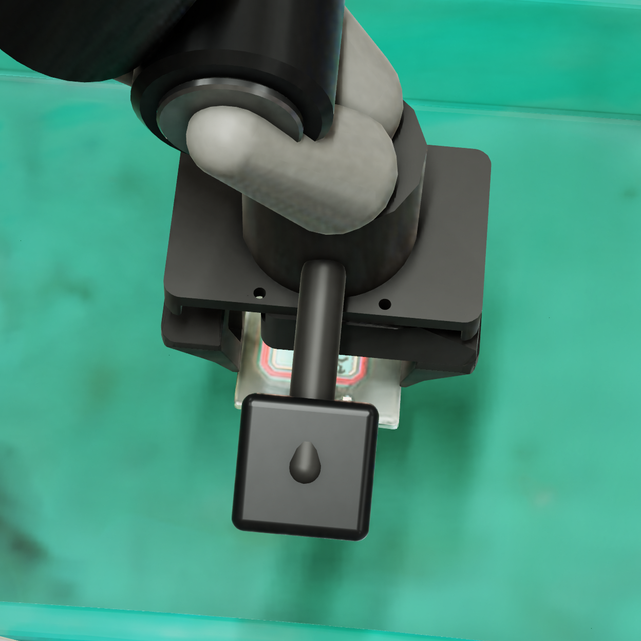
[request] depth of point (364, 24)
[reply] Maybe 95.8cm.
[request] Find the distance between point (493, 54) and the camera.
[reply] Point (493, 54) sits about 96.8cm away.
[request] How far does point (95, 479) lie from the point of view of this shot?
[reply] 91.4cm.
[request] Which is the far one, point (436, 460) or point (238, 133)?
[reply] Point (436, 460) is the farther one.
[request] How do point (523, 212) and point (479, 242) compare, which is closer to the camera?
[reply] It looks like point (479, 242) is nearer.
